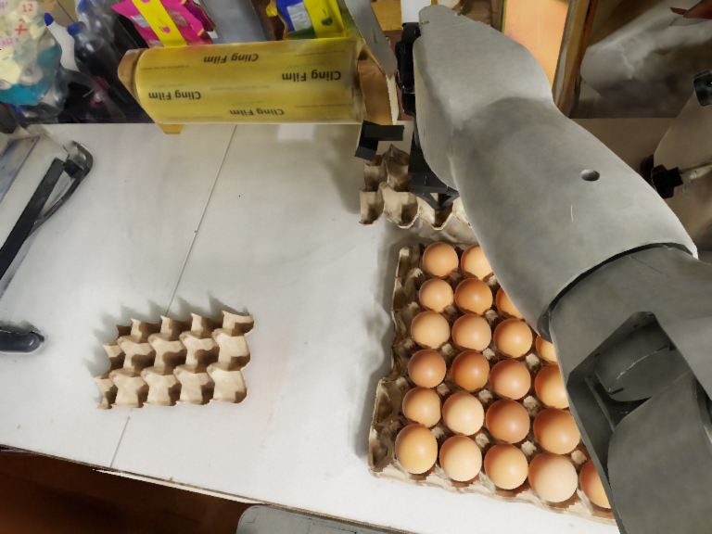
Prompt: Which object has the greater depth, the small paper egg tray at (153, 361) or the brown egg at (510, 473)?
Response: small paper egg tray

Prompt: Is the black handle at (35, 341) more distant from the camera than 29 centimetres? (Y/N)
Response: Y

Prompt: Roughly how far is the black handle at (35, 341) from the pink snack sachet at (140, 13) in the actual scene in centimetres? A rough figure will do. Leave out the unit.
Response: 53

